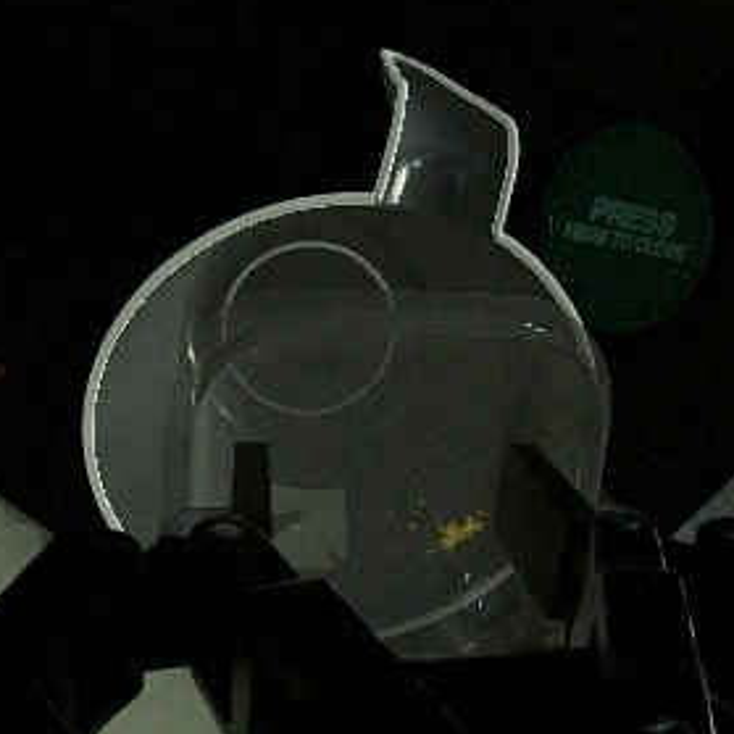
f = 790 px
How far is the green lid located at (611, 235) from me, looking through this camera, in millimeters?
approximately 321 millimeters

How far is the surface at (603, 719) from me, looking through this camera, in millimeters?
approximately 81 millimeters

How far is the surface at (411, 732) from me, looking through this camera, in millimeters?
approximately 73 millimeters

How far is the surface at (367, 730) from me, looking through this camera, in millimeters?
approximately 73 millimeters

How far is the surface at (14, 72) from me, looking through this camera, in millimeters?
approximately 269 millimeters

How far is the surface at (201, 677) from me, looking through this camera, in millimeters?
approximately 116 millimeters

